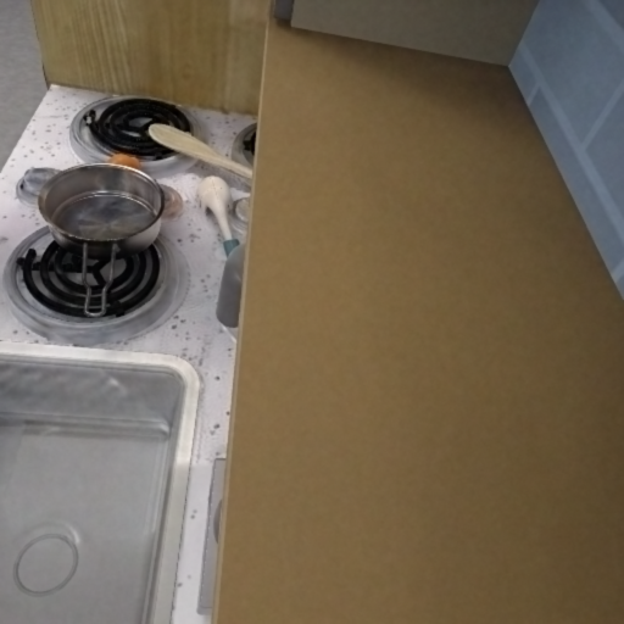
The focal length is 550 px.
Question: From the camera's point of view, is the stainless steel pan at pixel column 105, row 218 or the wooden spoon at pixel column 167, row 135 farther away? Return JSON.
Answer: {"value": "wooden spoon"}

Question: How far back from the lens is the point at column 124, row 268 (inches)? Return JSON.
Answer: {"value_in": 18.0}

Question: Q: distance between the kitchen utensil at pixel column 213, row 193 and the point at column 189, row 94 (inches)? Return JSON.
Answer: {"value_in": 7.3}

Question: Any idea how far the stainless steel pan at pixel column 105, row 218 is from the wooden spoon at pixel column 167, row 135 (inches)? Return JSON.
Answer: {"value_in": 5.3}

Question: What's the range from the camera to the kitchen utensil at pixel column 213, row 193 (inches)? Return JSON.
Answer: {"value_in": 20.3}

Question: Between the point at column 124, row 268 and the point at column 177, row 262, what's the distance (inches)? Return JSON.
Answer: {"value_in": 1.8}

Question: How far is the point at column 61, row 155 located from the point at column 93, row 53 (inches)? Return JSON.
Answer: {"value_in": 5.2}

